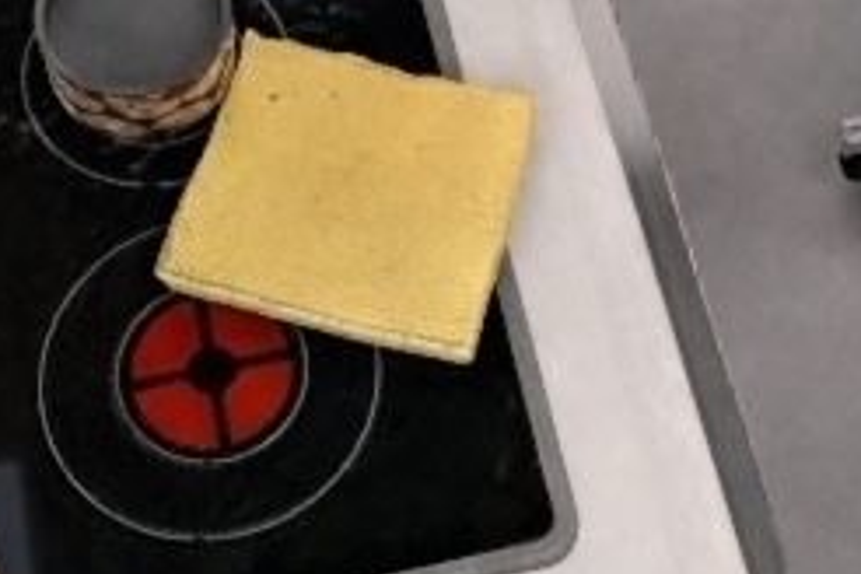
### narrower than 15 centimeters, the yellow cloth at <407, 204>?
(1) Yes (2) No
(1)

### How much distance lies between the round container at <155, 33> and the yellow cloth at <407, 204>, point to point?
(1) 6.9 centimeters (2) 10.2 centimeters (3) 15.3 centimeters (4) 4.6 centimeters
(2)

